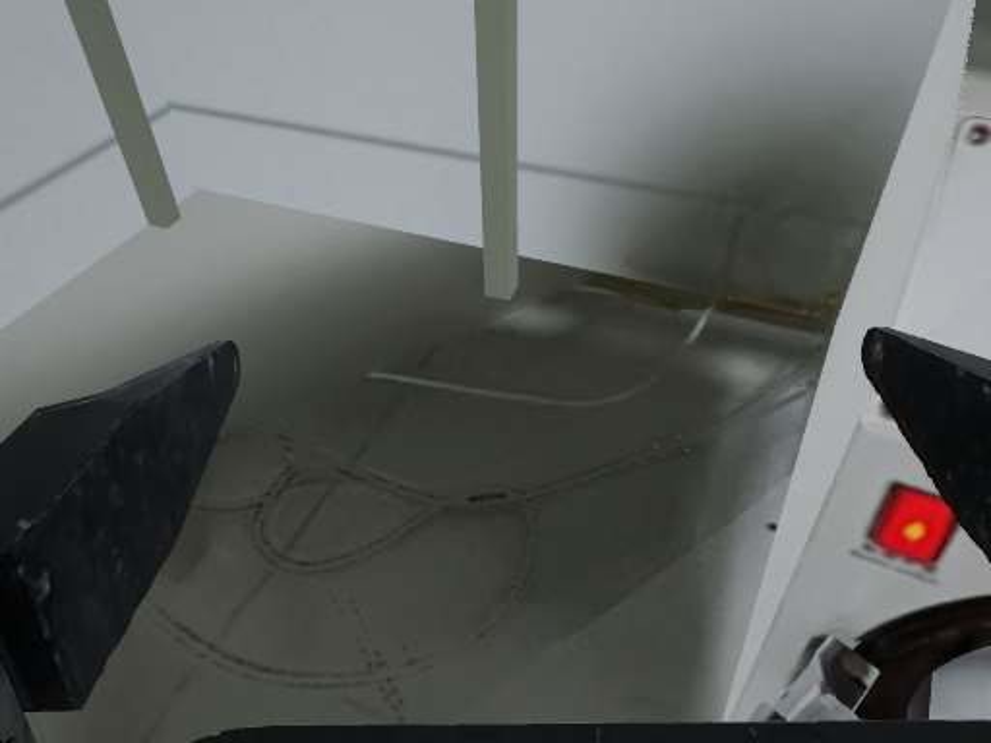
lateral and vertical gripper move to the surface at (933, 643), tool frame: right 6.3 inches, then down 6.9 inches
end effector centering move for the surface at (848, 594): right 4.9 inches, then down 6.0 inches
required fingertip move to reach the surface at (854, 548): right 4.7 inches, then down 5.0 inches, then forward 3.5 inches
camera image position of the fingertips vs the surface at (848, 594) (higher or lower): higher
